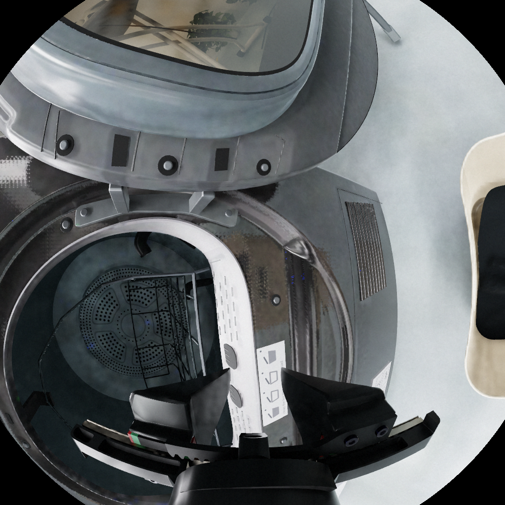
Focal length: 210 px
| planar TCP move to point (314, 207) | 7.8 cm to the right, 14.9 cm up |
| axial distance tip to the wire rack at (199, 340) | 11.9 cm |
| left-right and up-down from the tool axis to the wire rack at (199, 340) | 7.3 cm to the left, 2.6 cm down |
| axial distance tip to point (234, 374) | 11.2 cm |
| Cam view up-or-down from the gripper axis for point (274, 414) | Down |
